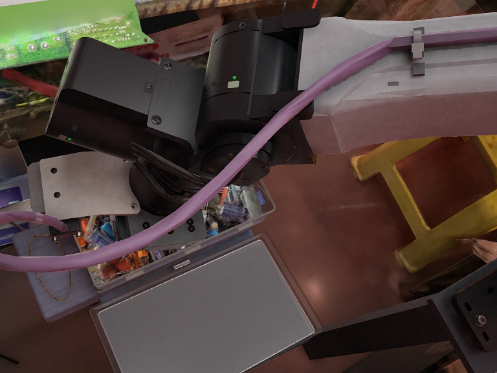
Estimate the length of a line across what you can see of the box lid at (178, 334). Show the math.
Real span: about 20.3 cm
Endpoints: (112, 367), (295, 278)
Span in the image = sqrt((295 - 112)^2 + (367 - 278)^2) = 203 px
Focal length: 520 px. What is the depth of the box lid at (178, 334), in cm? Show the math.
Distance = focal length * real span / span in the image = 520 * 20.3 / 203 = 52.0 cm
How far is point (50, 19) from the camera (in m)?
0.493
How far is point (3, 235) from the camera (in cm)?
104.7
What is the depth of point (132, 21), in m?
0.514
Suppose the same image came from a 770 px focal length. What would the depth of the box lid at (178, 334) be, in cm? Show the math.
Distance = focal length * real span / span in the image = 770 * 20.3 / 203 = 77.0 cm
